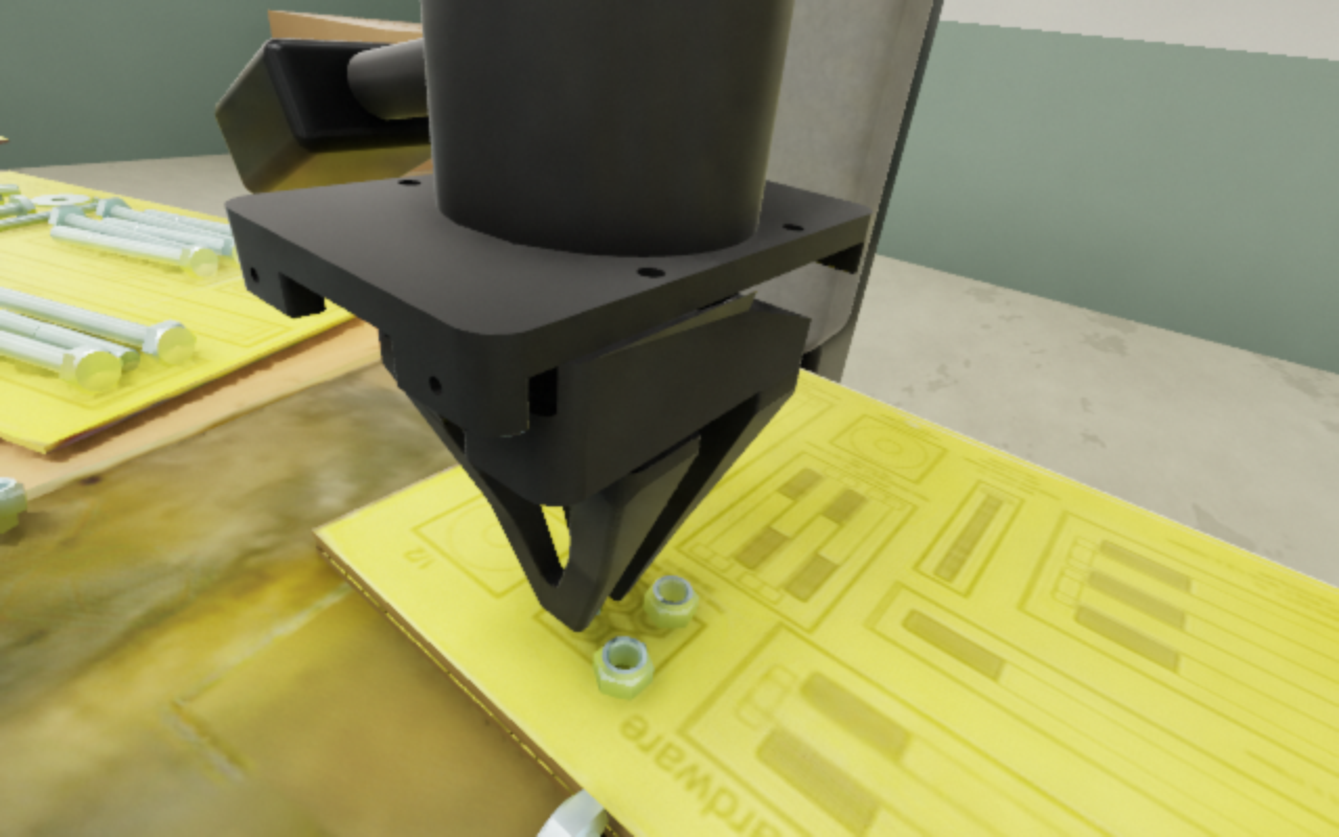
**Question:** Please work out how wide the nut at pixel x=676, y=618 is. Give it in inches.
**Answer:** Roughly 0.6 in.

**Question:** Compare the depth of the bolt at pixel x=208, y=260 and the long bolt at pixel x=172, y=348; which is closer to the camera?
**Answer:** The long bolt.

